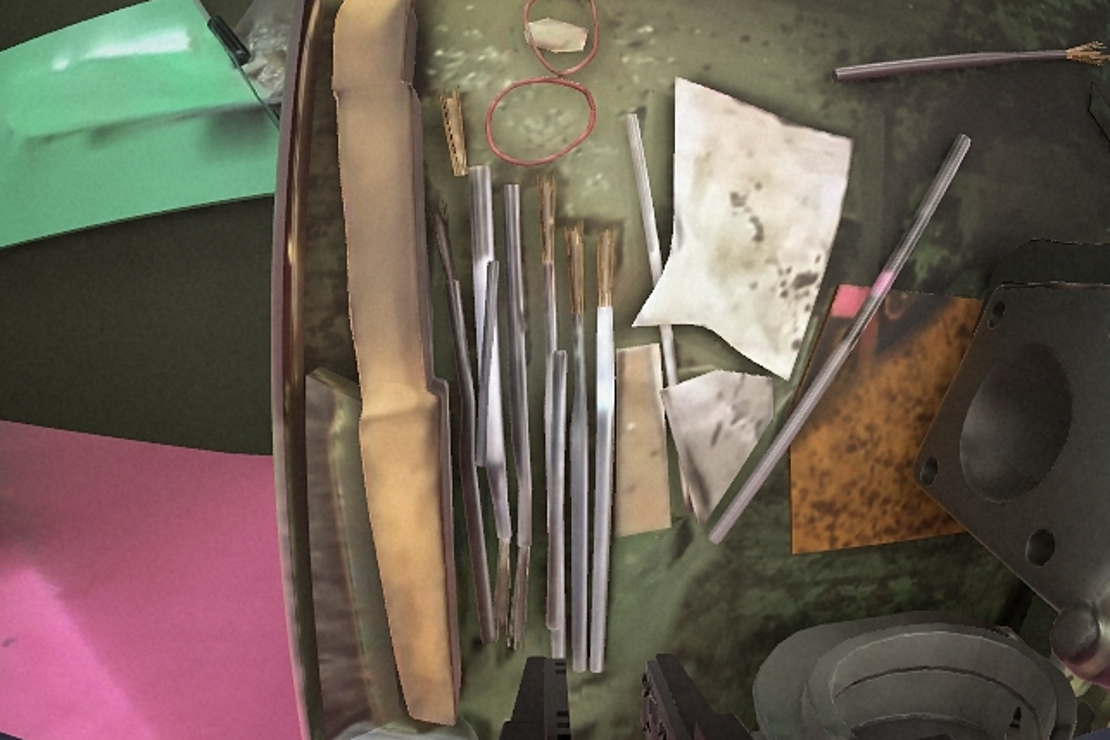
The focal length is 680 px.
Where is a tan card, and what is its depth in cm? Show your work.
Pixel: (646, 464)
Edges: (643, 345), (643, 531)
Size in the image = 531 - 345 = 186 px
Actual size ≈ 6.0 cm
Distance = focal length · actual size / size in the image = 680 · 6.0 / 186 = 21.9 cm
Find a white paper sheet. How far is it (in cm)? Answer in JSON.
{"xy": [744, 266], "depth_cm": 19.6}
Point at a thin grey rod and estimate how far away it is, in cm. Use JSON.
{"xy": [639, 166], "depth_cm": 19.0}
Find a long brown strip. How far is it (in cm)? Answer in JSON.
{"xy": [403, 601], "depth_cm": 19.0}
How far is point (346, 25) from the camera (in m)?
0.160
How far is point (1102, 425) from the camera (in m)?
0.123
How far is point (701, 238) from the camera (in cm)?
19.3
